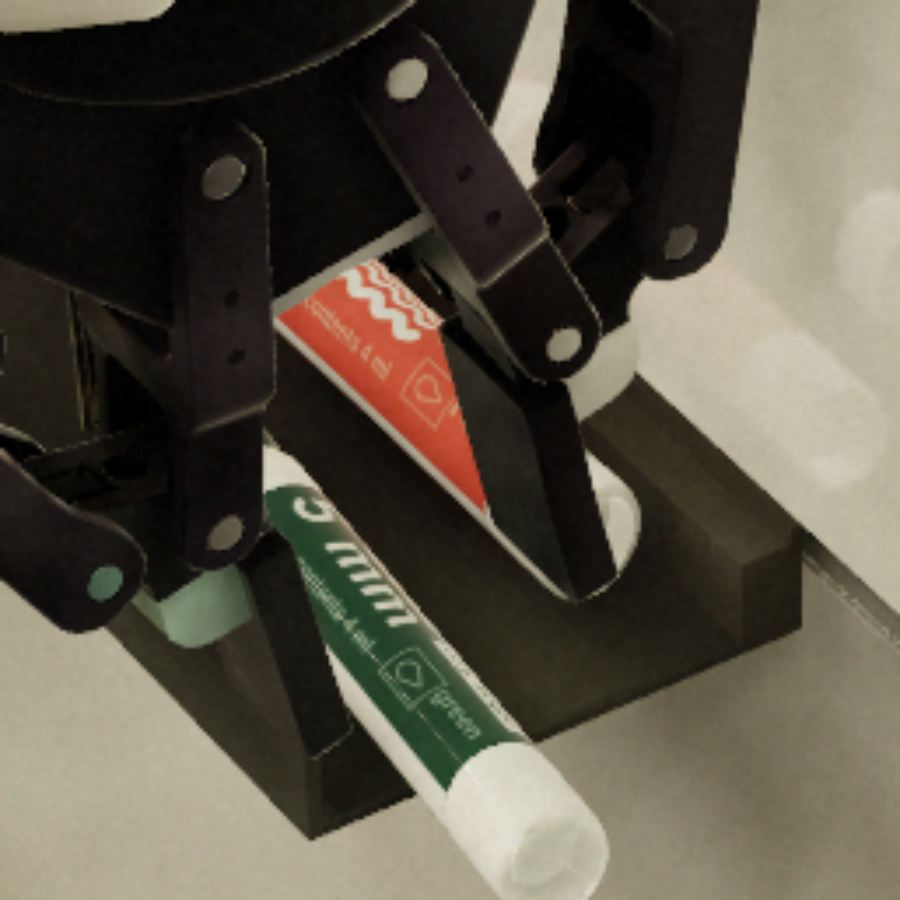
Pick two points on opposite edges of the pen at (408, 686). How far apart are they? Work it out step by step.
Physical span ≈ 1.5 cm
Edges: (363, 724), (451, 651)
Span in the image = √((451 − 363)² + (724 − 651)²) = 114 px
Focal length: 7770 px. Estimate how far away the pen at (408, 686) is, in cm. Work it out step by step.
Depth = focal length × physical span / span in the image = 7770 × 1.5 / 114 = 102.2 cm
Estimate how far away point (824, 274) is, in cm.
103.7
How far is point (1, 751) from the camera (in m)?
1.374
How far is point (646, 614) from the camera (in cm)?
108.5
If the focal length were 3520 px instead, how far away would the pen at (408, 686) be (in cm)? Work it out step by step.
Depth = focal length × physical span / span in the image = 3520 × 1.5 / 114 = 46.3 cm
